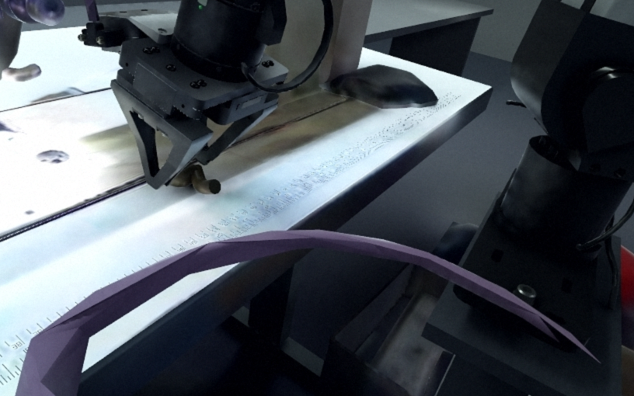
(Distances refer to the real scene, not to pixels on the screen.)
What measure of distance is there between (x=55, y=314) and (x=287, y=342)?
3.109ft

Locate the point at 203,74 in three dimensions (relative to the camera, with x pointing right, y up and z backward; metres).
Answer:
(-0.069, 0.075, -0.274)

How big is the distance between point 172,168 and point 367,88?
35.6 centimetres

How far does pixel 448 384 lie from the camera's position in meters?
0.39

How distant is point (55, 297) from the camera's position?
0.24m

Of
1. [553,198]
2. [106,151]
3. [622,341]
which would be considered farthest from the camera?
[622,341]

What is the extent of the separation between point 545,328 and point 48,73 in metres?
0.55

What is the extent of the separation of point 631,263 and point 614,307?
94.5 cm

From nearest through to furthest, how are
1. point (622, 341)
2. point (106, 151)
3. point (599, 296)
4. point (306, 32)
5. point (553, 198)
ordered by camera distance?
point (553, 198) < point (599, 296) < point (106, 151) < point (306, 32) < point (622, 341)

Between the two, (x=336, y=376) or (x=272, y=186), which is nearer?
(x=272, y=186)

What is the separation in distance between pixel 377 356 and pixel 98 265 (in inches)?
22.99

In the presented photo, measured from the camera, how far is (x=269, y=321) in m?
1.10

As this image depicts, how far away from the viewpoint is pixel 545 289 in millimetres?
269

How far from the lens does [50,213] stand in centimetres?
30.0

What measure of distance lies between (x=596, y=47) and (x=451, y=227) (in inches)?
38.78

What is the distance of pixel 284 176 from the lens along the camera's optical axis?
0.40 meters

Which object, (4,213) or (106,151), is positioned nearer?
(4,213)

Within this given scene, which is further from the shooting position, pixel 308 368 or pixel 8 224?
pixel 308 368

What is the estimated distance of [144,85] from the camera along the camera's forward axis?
26.4cm

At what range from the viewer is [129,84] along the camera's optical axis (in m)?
0.27

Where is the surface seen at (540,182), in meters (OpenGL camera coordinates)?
(0.137, 0.010, -0.288)

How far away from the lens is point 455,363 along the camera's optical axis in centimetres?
37.3

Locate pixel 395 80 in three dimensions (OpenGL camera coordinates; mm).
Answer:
(105, 160, -624)
